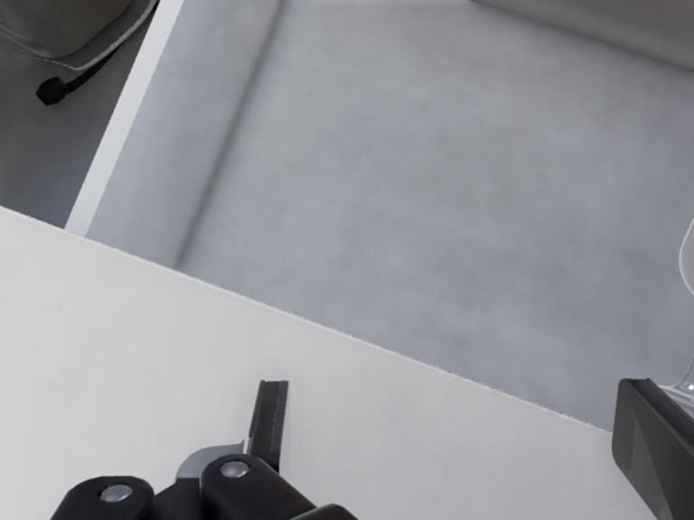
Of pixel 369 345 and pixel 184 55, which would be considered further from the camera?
pixel 184 55

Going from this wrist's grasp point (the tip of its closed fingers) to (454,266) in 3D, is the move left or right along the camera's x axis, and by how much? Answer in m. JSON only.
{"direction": "right", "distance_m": 0.039}

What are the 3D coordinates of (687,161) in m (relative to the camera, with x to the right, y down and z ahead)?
(0.205, -0.060, 0.402)

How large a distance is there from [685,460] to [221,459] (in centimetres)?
8.7

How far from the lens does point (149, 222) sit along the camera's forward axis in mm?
350

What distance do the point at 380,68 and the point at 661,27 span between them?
0.16 m

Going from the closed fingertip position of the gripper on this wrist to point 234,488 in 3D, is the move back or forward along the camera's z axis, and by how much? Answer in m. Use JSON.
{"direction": "back", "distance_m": 0.063}

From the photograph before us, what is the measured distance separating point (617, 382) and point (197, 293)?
273mm

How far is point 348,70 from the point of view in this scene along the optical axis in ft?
1.39

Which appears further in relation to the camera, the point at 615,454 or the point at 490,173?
the point at 490,173

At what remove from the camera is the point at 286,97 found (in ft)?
1.39

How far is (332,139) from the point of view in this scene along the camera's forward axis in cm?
41.7

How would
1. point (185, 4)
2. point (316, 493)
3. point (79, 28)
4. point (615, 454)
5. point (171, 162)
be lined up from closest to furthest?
point (615, 454)
point (316, 493)
point (185, 4)
point (171, 162)
point (79, 28)

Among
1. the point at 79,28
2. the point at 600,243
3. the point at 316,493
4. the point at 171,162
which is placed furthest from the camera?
the point at 79,28

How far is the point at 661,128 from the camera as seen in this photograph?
1.331 ft

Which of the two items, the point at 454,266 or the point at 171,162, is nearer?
the point at 171,162

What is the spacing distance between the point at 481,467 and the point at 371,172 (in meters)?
0.24

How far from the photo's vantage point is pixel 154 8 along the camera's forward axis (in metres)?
1.01

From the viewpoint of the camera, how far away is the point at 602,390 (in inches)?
15.30

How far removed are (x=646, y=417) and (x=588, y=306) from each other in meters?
0.26

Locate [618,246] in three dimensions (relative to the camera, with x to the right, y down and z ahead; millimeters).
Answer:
(162, -8, 398)

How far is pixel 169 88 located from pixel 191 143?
5.2 centimetres

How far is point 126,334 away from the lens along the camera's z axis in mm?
219

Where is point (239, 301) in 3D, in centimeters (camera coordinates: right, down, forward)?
(-3.5, 1.4, 21.9)

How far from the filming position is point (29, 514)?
0.21 meters

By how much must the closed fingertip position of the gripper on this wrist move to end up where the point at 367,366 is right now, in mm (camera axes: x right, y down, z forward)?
(-19, -1, 45)

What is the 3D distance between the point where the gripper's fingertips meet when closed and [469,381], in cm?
4.4
